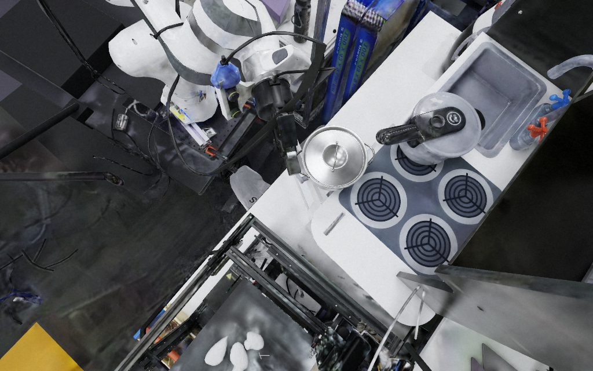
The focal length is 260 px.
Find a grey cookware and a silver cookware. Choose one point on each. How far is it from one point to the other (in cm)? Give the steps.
Grey cookware: at (450, 138), depth ≈ 46.1 cm
Silver cookware: at (330, 168), depth ≈ 46.1 cm
Gap across the image ≈ 22.2 cm
Depth gap = 46.1 - 46.1 = 0.0 cm
Distance = √(gap across the image² + depth gap²) = √(22.2² + 0.0²) = 22.2 cm
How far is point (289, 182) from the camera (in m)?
1.065
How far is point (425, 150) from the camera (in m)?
0.482
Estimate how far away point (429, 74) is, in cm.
121.2
